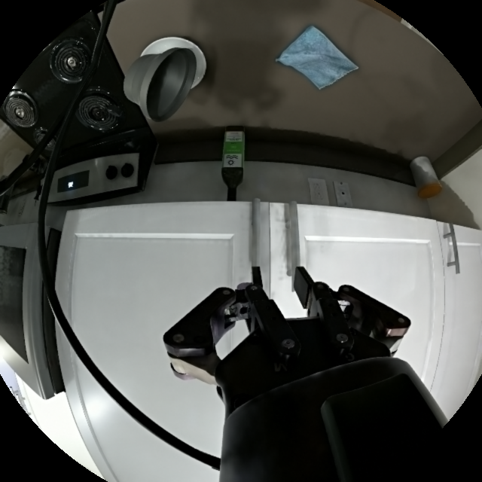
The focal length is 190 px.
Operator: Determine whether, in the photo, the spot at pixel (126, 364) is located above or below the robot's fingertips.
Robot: Below
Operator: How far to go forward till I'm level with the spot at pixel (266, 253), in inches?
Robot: 4.3 inches
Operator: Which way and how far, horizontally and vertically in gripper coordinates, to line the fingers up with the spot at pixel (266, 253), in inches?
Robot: 0.2 inches right / 0.7 inches down
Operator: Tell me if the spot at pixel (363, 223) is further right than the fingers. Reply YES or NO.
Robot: YES
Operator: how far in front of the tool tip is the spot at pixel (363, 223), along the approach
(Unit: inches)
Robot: 5.5 inches
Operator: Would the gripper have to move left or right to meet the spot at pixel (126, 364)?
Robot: Left
